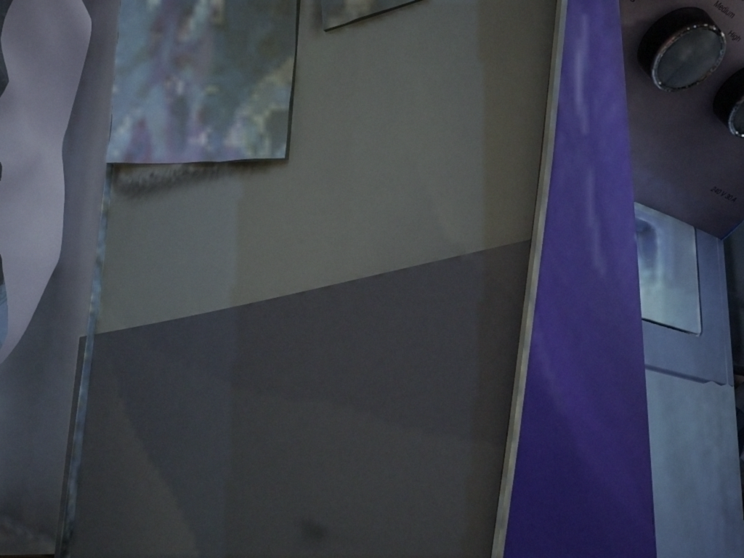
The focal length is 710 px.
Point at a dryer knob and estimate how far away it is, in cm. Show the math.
Position in the image: (681, 38)
Endpoints: (655, 21), (708, 77)
Span in the image = sqrt((708 - 655)^2 + (77 - 21)^2) = 77 px
True span ≈ 5.4 cm
Distance from the camera = focal length * true span / span in the image = 710 * 5.4 / 77 = 49.8 cm
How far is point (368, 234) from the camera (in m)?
0.097
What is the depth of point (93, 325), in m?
0.133
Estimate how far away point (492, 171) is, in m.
0.087
